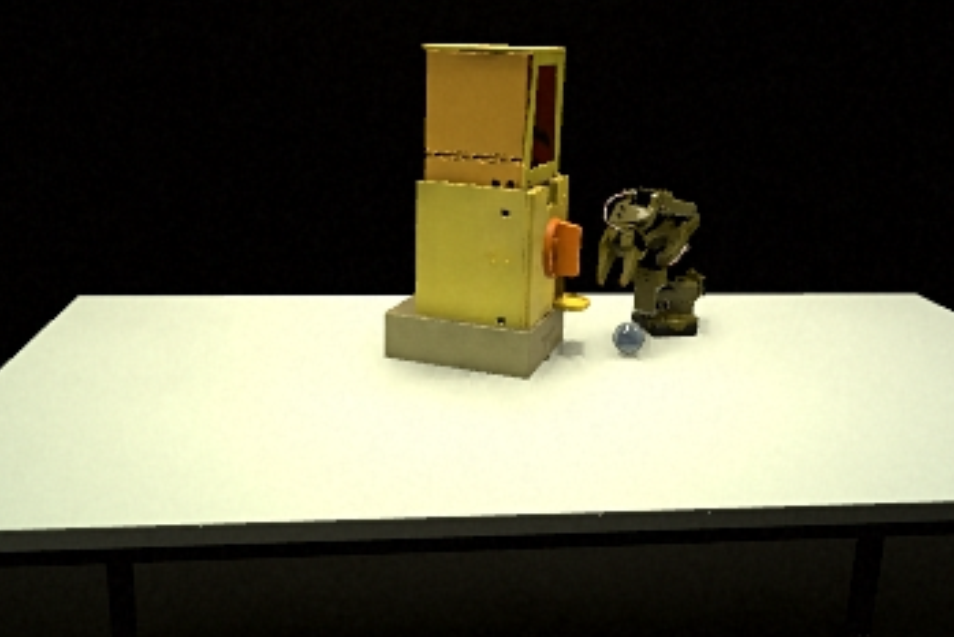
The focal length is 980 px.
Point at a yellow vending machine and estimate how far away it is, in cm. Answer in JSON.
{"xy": [490, 233], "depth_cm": 140.7}
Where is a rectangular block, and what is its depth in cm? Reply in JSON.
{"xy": [427, 334], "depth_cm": 146.8}
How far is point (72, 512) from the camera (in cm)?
99.9
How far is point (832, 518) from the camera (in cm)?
107.3
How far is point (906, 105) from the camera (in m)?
2.850
